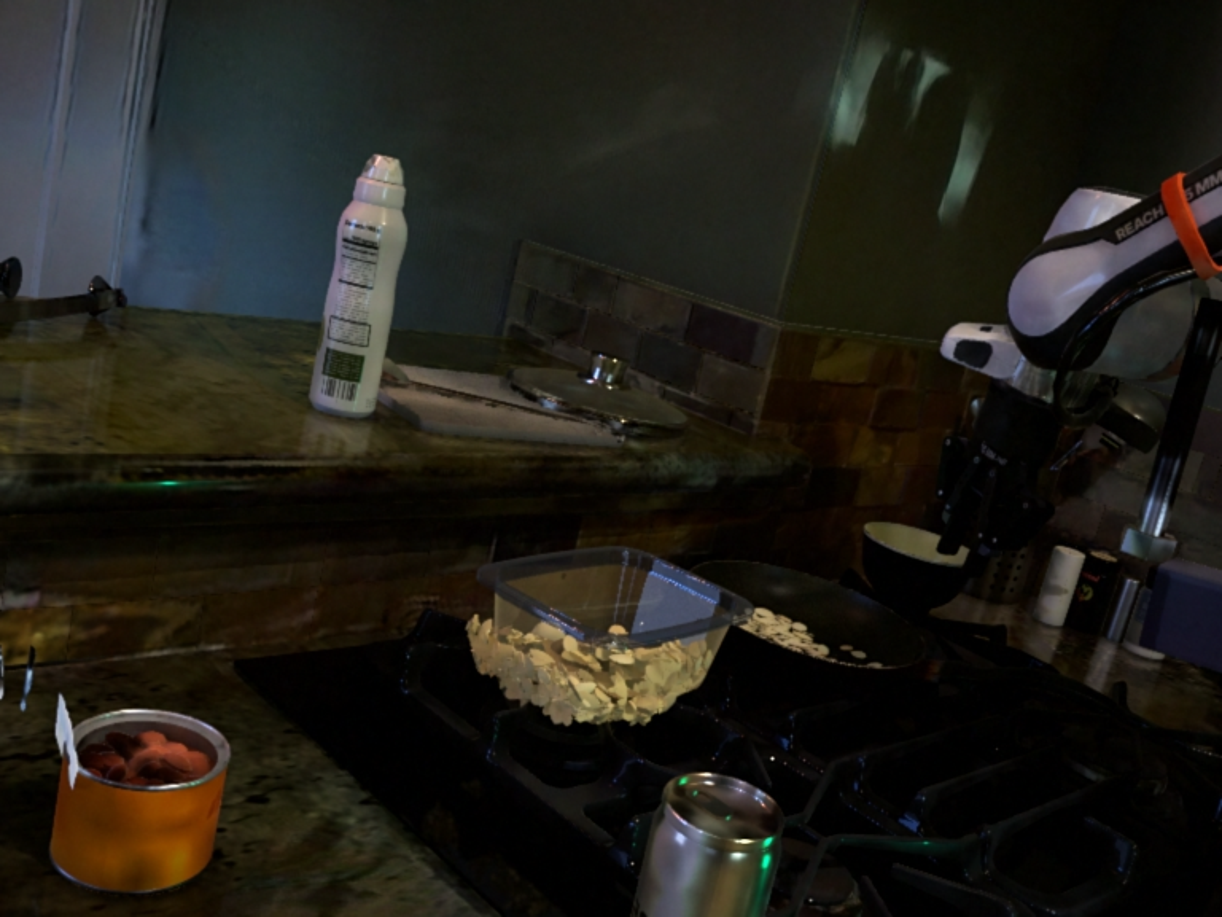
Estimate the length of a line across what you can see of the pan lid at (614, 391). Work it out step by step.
Physical size ≈ 15.7 cm
Endpoints: (536, 367), (685, 414)
Size in pixels = √((685 - 536)² + (414 - 367)²) = 156 px
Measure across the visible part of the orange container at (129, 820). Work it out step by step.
Physical size ≈ 10.3 cm
Endpoints: (118, 895), (147, 710)
Size in pixels = √((147 - 118)² + (895 - 710)²) = 187 px
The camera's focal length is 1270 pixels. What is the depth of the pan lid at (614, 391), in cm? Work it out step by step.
Distance = focal length · physical size / size in pixels = 1270 · 15.7 / 156 = 127.8 cm
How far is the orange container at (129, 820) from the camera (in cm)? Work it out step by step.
Distance = focal length · physical size / size in pixels = 1270 · 10.3 / 187 = 70.0 cm
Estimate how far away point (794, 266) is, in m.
1.296
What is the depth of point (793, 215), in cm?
129.7
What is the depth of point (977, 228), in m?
1.501
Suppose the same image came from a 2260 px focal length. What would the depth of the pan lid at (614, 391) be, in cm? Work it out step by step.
Distance = focal length · physical size / size in pixels = 2260 · 15.7 / 156 = 227.4 cm
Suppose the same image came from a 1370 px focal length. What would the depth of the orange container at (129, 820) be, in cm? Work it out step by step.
Distance = focal length · physical size / size in pixels = 1370 · 10.3 / 187 = 75.5 cm
